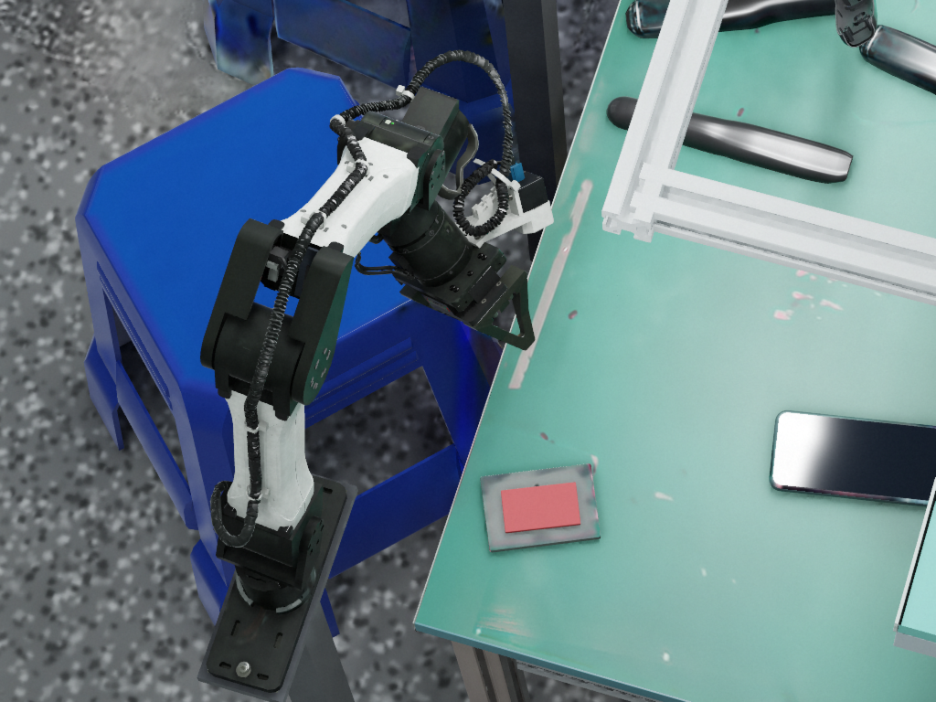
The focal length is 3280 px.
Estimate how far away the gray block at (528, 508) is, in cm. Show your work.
Real size ≈ 10.0 cm
Endpoints: (485, 514), (595, 500)
Apparent size = √((595 − 485)² + (514 − 500)²) = 111 px
Distance from the camera = focal length × real size / apparent size = 3280 × 10.0 / 111 = 295.5 cm
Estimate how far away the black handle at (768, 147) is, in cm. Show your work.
Real size ≈ 3.7 cm
Endpoints: (763, 168), (773, 129)
Apparent size = √((773 − 763)² + (168 − 129)²) = 40 px
Distance from the camera = focal length × real size / apparent size = 3280 × 3.7 / 40 = 303.4 cm
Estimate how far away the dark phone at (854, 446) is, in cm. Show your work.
Real size ≈ 7.6 cm
Endpoints: (849, 498), (858, 417)
Apparent size = √((858 − 849)² + (498 − 417)²) = 81 px
Distance from the camera = focal length × real size / apparent size = 3280 × 7.6 / 81 = 307.8 cm
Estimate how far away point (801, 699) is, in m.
2.871
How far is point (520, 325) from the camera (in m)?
2.894
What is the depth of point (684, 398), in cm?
297.9
